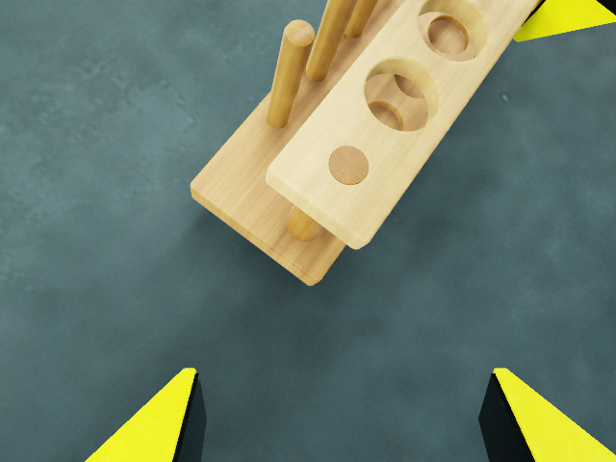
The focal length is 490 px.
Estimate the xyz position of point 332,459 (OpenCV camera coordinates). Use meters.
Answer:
(0.011, 0.107, 0.231)

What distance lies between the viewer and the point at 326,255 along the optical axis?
0.667ft

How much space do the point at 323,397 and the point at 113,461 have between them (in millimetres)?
152

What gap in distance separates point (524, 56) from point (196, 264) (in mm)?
229

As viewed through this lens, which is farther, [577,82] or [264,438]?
[577,82]

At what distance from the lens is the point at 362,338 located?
0.245 meters

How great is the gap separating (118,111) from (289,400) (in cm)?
16.5

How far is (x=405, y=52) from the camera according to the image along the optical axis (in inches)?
5.82

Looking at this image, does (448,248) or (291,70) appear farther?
(448,248)

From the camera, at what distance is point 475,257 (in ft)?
0.871

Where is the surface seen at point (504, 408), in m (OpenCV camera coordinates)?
(0.043, 0.039, 0.109)

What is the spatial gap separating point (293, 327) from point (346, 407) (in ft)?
0.149

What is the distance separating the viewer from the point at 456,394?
24.8 centimetres

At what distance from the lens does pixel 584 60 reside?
30.7cm

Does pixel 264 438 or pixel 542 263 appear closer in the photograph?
pixel 264 438

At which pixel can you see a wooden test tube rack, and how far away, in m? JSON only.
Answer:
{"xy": [338, 165], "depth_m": 0.136}

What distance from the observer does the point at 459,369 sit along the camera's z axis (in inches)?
9.87

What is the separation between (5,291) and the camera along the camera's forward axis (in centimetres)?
22.1
